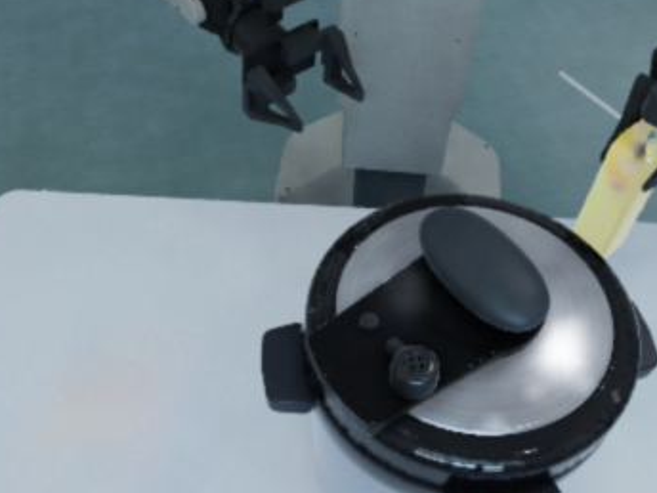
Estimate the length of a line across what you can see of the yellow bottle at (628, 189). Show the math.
Real size: about 5.6 cm
Edges: (598, 174), (647, 199)
Size in the image = sqrt((647 - 598)^2 + (199 - 174)^2) = 55 px
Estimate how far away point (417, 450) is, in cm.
44.6
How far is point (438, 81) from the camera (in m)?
0.95
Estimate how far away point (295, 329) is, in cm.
56.1
